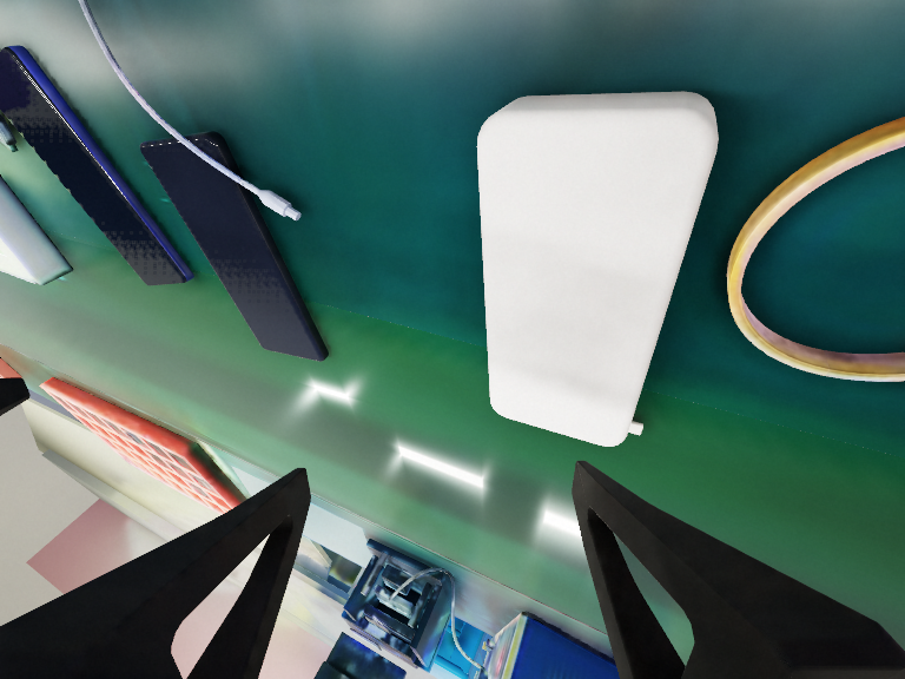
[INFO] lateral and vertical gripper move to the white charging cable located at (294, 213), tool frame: Left 8 cm, then up 7 cm.
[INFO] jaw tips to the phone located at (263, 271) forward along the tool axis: 16 cm.
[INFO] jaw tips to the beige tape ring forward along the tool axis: 3 cm.
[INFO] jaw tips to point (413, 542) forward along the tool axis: 27 cm.
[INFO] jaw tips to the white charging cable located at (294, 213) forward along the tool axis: 12 cm.
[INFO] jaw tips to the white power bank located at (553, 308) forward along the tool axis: 5 cm.
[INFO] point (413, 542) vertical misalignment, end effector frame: Down 36 cm.
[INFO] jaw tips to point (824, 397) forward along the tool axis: 4 cm.
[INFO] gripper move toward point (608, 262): Right 6 cm, then up 7 cm, then forward 3 cm.
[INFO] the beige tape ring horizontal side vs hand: Right.
